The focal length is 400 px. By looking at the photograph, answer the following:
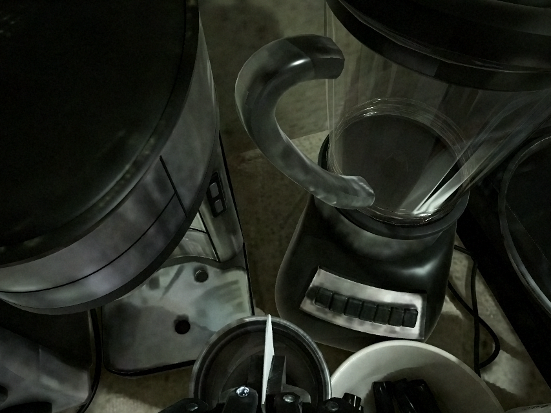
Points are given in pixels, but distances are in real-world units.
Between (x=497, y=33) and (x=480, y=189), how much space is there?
1.145ft

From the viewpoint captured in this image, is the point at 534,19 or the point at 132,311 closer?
the point at 534,19

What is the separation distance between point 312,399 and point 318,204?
16.4 cm

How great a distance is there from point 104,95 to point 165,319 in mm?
302

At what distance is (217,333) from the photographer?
0.24 meters

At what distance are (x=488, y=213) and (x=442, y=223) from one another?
16.4 centimetres

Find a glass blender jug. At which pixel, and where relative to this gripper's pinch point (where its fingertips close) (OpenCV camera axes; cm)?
(407, 133), offset (7.3, -12.4, 0.2)

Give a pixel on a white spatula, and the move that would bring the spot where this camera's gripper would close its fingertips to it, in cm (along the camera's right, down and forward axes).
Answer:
[267, 355], offset (0.0, -2.1, -3.1)

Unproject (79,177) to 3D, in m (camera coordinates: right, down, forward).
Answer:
(-0.072, -0.011, 0.147)

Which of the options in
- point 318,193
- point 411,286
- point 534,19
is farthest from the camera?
point 411,286

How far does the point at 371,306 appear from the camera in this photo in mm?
345

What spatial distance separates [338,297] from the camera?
1.149 ft

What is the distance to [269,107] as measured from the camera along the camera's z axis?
0.595 ft

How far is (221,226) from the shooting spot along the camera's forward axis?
0.38m

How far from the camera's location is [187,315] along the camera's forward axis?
41.3 centimetres

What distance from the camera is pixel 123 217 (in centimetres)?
15.5

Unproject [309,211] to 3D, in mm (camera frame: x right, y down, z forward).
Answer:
(33, 5, 383)

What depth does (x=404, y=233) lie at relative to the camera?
0.993ft

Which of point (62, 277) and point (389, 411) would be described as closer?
point (62, 277)
